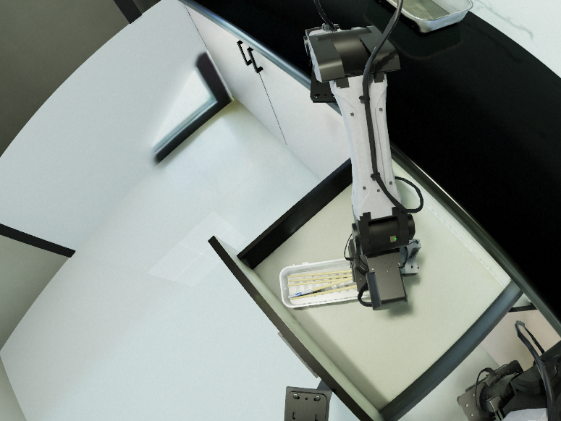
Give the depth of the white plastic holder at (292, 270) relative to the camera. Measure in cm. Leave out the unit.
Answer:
77.8
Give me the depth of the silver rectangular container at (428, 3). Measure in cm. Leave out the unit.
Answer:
77.4
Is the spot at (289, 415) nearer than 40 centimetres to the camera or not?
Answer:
No
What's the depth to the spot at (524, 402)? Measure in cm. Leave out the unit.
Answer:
18.8
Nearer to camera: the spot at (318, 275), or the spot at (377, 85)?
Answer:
spot at (377, 85)
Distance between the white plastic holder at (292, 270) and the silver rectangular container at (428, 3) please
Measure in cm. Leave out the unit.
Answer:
87.0
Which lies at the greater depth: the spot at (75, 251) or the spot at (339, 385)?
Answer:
spot at (75, 251)
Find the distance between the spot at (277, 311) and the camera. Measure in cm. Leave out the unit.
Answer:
66.4
